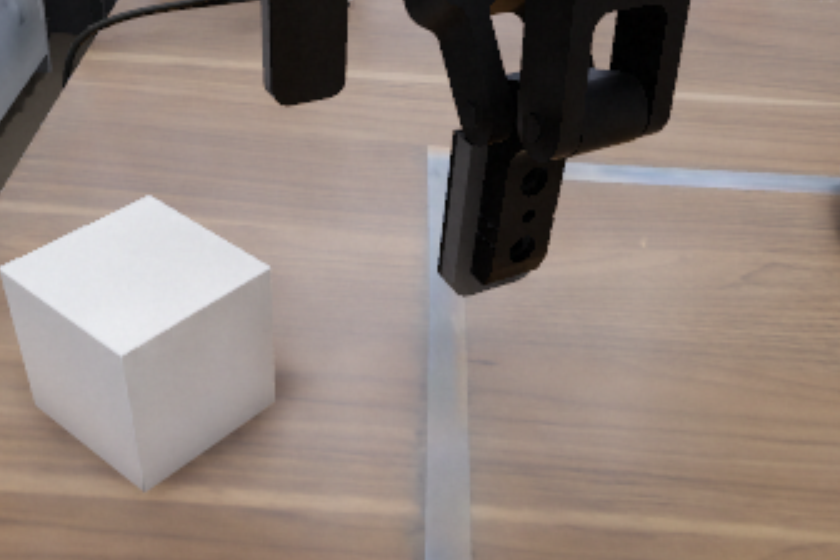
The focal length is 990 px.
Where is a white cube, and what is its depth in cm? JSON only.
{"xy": [98, 328], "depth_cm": 31.6}
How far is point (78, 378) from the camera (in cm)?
33.9
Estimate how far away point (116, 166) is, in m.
0.511
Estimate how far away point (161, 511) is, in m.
0.348
